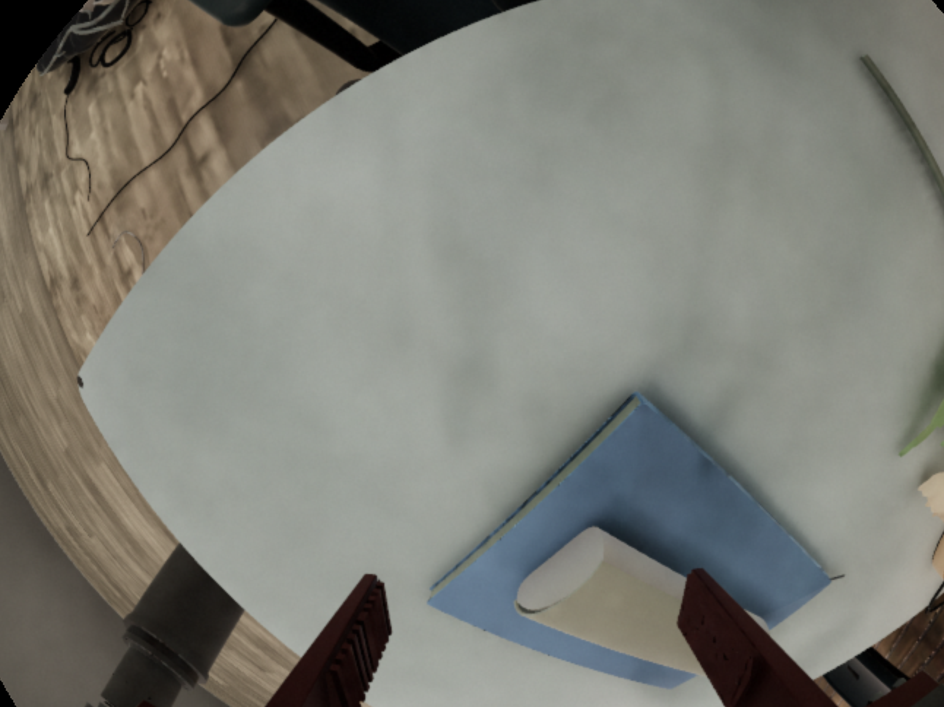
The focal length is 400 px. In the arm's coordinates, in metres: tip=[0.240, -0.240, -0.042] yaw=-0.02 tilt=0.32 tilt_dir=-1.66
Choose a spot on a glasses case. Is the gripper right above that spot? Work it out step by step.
Glasses case: at (613, 614)
Where the gripper would land: (534, 510)
Offset right in the image ≈ 0.033 m
Offset up in the image ≈ -0.031 m
Image right, in the arm's axes = (cos(yaw), sin(yaw)) = (cos(-0.02), sin(-0.02)) = (1.000, -0.020)
Image up, in the arm's axes = (-sin(yaw), cos(yaw)) = (0.020, 1.000)
Move = offset right · image right + offset up · image up = 0.033 · (1.000, -0.020) + (-0.031) · (0.020, 1.000) = (0.032, -0.032) m
Goal = tip + move = (0.240, -0.240) + (0.032, -0.032) = (0.272, -0.272) m
Length of the move = √(0.032² + (-0.032)²) = 0.045 m
Lined up (within 0.02 m)? 0.045 ≥ 0.02, so no
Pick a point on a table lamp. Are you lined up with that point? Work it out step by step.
Table lamp: at (935, 557)
Where the gripper would land: (534, 510)
Offset right in the image ≈ 0.387 m
Offset up in the image ≈ -0.111 m
Image right, in the arm's axes = (cos(yaw), sin(yaw)) = (cos(-0.02), sin(-0.02)) = (1.000, -0.020)
Image up, in the arm's axes = (-sin(yaw), cos(yaw)) = (0.020, 1.000)
Move = offset right · image right + offset up · image up = 0.387 · (1.000, -0.020) + (-0.111) · (0.020, 1.000) = (0.385, -0.119) m
Goal = tip + move = (0.240, -0.240) + (0.385, -0.119) = (0.625, -0.359) m
Length of the move = √(0.385² + (-0.119)²) = 0.403 m
Lined up (within 0.02 m)? 0.403 ≥ 0.02, so no
